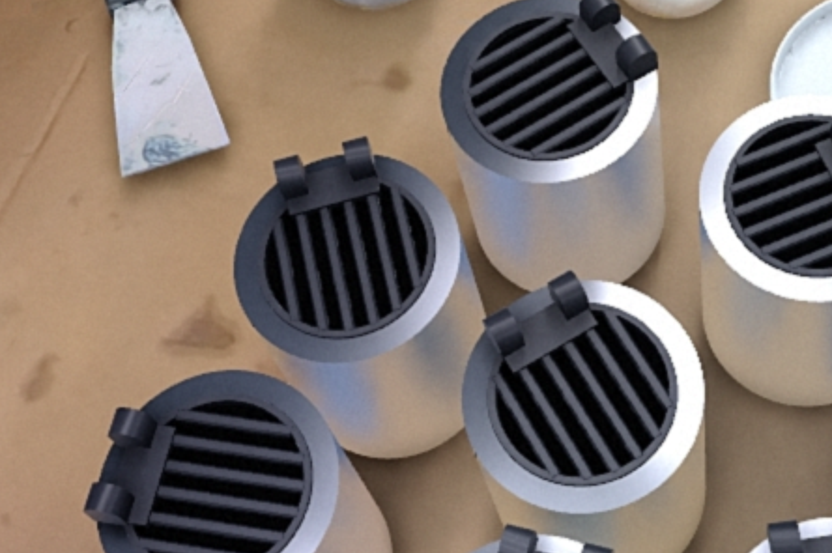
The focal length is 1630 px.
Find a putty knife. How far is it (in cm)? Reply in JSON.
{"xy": [174, 94], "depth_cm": 75.5}
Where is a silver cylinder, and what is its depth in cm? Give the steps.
Pixel: (399, 333)
Opposite edges: (258, 334), (470, 268)
Size in the image = √((470 − 258)² + (334 − 268)²) = 222 px
Real size ≈ 8.0 cm
Depth = focal length × real size / size in the image = 1630 × 8.0 / 222 = 58.7 cm
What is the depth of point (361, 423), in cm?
62.8
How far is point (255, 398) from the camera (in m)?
0.57
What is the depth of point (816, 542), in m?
0.52
